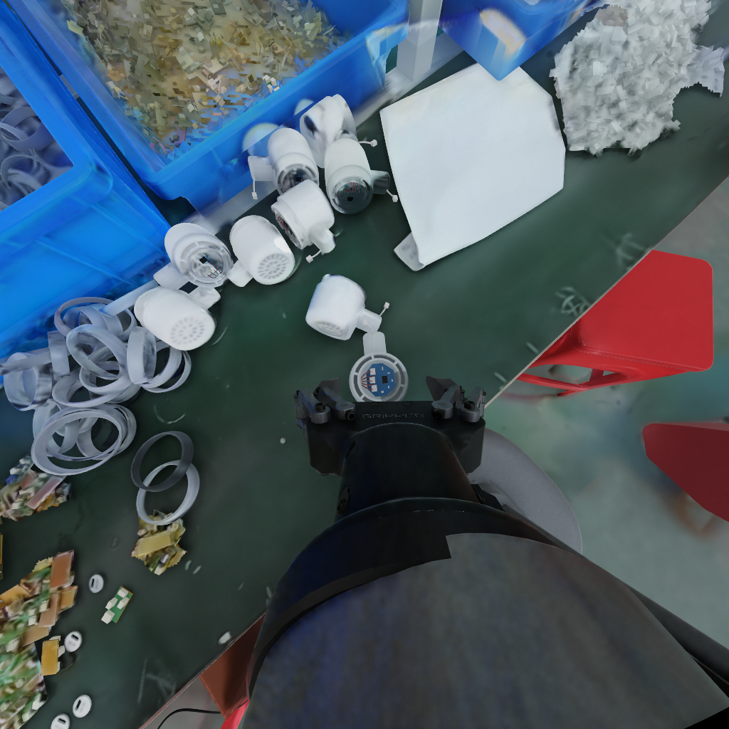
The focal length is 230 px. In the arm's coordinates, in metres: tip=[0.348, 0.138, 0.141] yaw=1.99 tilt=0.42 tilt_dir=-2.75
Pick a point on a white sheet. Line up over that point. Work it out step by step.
White sheet: at (457, 149)
Spot straight below the gripper: (380, 380)
Offset right in the picture ≈ 0.118 m
Offset up in the picture ≈ 0.324 m
Picture right, in the arm's axes = (cos(yaw), sin(yaw)) = (cos(1.99), sin(1.99)) = (-0.407, 0.913)
Picture up, in the arm's axes = (-sin(yaw), cos(yaw)) = (-0.913, -0.407)
Move = offset right * picture right + offset up * picture up = 0.118 * (-0.407, 0.913) + 0.324 * (-0.913, -0.407) = (-0.344, -0.024) m
New position = tip + move = (0.348, 0.138) + (-0.344, -0.024) = (0.004, 0.114) m
Length of the move = sqrt((-0.344)^2 + (-0.024)^2) = 0.345 m
Lined up before the move (within 0.02 m)? 0.345 >= 0.02, so no
